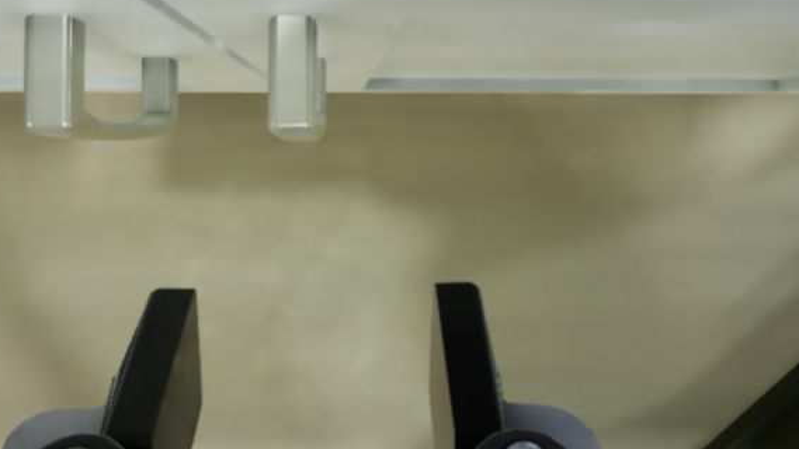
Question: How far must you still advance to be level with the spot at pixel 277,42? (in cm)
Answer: 10.2 cm.

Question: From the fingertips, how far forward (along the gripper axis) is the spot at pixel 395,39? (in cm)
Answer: 26.1 cm.

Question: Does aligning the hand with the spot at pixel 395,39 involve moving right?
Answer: Yes.

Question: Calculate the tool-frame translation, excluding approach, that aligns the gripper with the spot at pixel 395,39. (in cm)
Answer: 2.1 cm to the right / 3.3 cm down.

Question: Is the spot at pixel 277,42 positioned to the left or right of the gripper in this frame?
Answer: Left.

